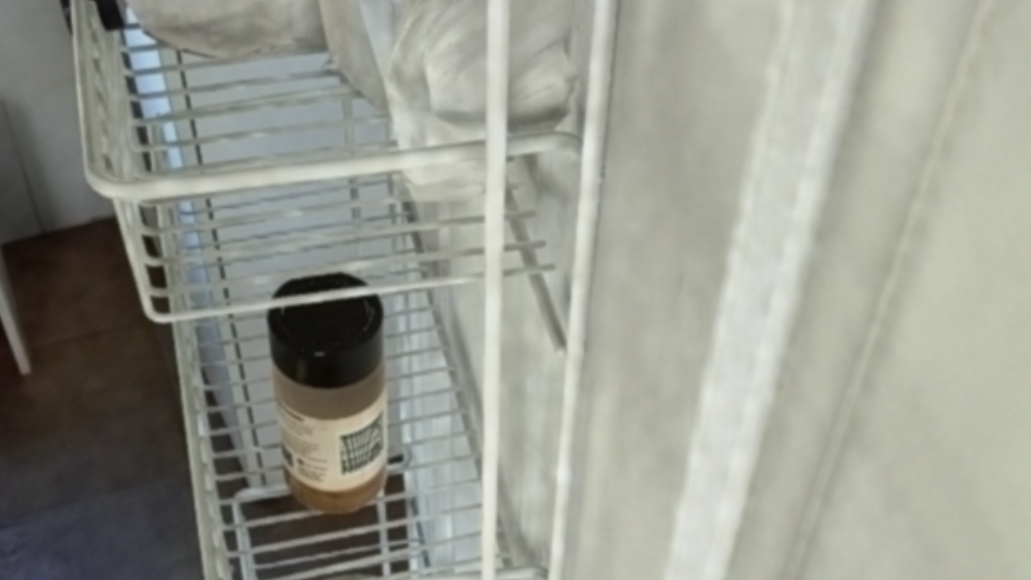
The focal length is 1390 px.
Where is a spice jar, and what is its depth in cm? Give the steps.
Pixel: (321, 434)
Opposite edges: (278, 437), (386, 434)
Size in the image = √((386 − 278)² + (437 − 434)²) = 108 px
Actual size ≈ 4.4 cm
Depth = focal length × actual size / size in the image = 1390 × 4.4 / 108 = 56.6 cm
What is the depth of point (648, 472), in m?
0.344
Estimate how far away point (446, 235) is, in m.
0.670
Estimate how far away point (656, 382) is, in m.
0.323
